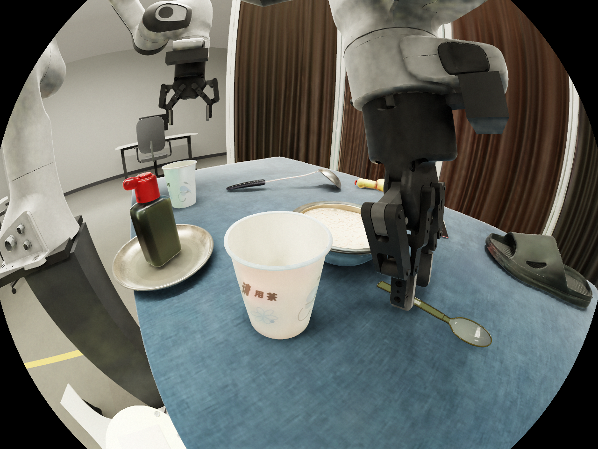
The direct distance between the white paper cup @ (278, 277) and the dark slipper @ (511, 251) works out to 16.1 inches.
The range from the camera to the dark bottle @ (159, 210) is 7.7 inches.
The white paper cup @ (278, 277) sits 4.4 inches from the camera.
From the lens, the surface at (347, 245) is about 9.3 inches away.
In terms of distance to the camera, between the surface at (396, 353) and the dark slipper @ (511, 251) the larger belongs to the dark slipper @ (511, 251).
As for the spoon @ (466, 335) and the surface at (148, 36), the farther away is the surface at (148, 36).
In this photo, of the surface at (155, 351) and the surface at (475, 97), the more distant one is the surface at (155, 351).
